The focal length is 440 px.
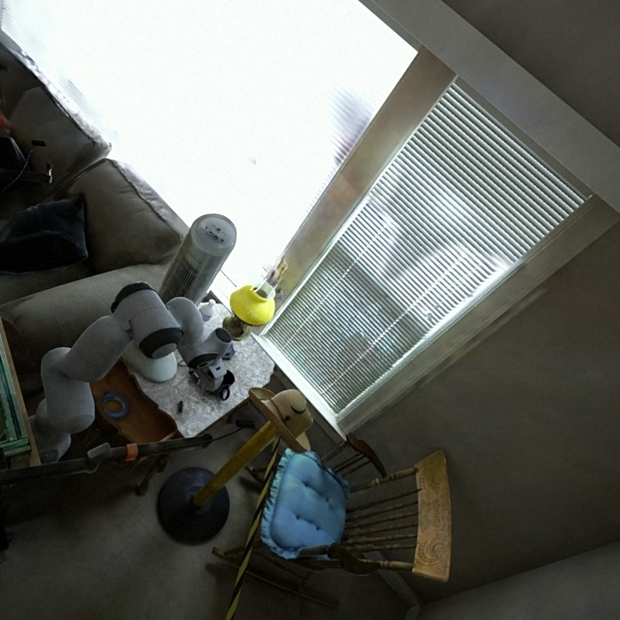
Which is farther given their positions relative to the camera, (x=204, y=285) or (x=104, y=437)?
(x=104, y=437)

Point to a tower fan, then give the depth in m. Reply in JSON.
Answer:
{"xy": [200, 274], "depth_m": 1.412}

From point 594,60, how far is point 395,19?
0.64 m

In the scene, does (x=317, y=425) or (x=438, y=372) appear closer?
(x=438, y=372)

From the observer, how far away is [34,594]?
159.5cm

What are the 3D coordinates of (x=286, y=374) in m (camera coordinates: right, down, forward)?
(-0.124, 0.336, 2.265)

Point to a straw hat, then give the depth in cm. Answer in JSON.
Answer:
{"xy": [274, 410], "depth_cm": 146.6}

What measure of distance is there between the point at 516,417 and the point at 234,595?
1224 millimetres

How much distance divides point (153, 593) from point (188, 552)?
0.21 m

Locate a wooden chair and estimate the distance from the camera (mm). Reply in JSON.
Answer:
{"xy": [430, 567], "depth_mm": 1594}

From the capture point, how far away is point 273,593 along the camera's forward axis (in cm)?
205.2

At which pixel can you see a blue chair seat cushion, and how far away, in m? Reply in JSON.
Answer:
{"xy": [294, 519], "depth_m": 1.841}

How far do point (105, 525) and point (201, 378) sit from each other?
0.82m

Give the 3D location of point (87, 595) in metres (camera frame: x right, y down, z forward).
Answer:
(-0.853, 1.097, 1.676)

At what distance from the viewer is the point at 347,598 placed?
2.23m

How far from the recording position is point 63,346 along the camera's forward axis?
63.55 inches

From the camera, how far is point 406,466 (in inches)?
82.28

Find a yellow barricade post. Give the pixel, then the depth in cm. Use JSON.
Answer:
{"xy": [191, 496], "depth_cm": 206.2}

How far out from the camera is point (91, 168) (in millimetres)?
1968

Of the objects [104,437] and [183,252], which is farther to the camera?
[104,437]

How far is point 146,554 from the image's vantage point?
6.128 ft

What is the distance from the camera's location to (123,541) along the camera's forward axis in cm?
185.3

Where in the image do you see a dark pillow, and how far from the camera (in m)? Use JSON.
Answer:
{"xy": [22, 246], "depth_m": 1.762}
